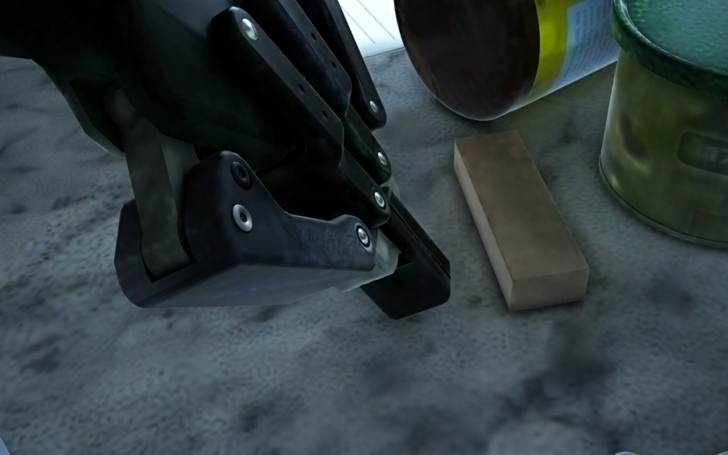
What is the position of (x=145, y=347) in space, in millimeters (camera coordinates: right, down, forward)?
(-70, 38, 239)

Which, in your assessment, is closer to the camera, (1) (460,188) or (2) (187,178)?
(2) (187,178)

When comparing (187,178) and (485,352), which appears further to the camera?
(485,352)

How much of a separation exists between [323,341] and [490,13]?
0.428 ft

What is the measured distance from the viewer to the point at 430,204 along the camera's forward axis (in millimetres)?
280

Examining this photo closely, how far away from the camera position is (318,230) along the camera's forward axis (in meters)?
0.158

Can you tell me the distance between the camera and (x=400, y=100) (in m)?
0.332

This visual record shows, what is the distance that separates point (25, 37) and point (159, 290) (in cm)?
5.0

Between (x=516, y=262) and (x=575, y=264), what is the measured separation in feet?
0.059

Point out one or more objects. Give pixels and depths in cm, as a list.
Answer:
- wooden block (542, 256): 23.5 cm

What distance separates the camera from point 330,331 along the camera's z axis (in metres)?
0.238

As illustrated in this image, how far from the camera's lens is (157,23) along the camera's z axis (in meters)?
0.139

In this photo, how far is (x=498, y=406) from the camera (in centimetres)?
21.4

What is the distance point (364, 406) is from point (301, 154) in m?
0.083

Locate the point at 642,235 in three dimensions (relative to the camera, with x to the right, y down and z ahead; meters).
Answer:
(0.097, 0.003, 0.261)

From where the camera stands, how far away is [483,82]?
288 mm

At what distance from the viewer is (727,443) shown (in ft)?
0.659

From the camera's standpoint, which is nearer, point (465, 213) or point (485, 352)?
point (485, 352)
